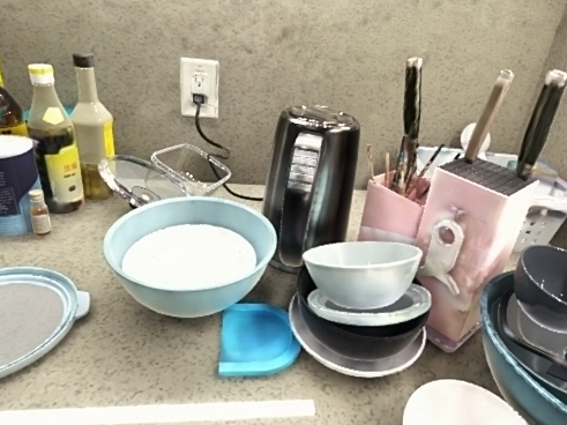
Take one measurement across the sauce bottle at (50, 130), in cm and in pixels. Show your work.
True size ≈ 25.0 cm
Edge pixels: (34, 64), (70, 212)
Apparent size = √((70 - 34)² + (212 - 64)²) = 152 px
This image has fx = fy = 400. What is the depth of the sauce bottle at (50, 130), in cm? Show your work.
Distance from the camera = focal length · true size / apparent size = 400 · 25.0 / 152 = 65.8 cm
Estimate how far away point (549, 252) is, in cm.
50.6
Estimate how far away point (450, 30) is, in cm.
81.7
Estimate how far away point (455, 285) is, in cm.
51.6
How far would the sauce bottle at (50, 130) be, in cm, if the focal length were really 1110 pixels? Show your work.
Distance from the camera = focal length · true size / apparent size = 1110 · 25.0 / 152 = 182.6 cm
